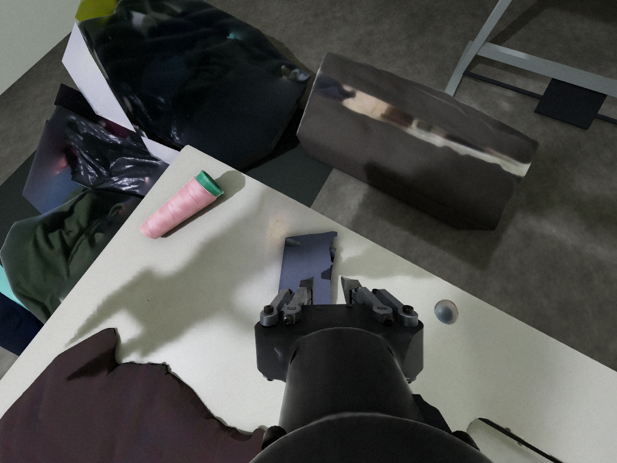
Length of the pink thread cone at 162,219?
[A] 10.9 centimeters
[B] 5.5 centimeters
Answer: A
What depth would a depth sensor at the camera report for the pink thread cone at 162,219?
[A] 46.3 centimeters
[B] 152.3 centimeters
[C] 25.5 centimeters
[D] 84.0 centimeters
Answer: C
